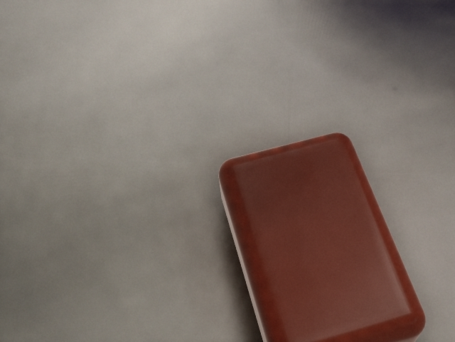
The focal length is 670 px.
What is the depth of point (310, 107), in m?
0.358
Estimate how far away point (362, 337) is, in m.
0.261
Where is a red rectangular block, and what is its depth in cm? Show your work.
Location: (315, 278)
Endpoints: (243, 273), (389, 230)
Apparent size = √((389 − 243)² + (273 − 230)²) = 152 px
Physical size ≈ 6.5 cm
Distance from the camera = focal length × physical size ÷ apparent size = 670 × 6.5 ÷ 152 = 28.7 cm
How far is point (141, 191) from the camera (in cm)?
33.8
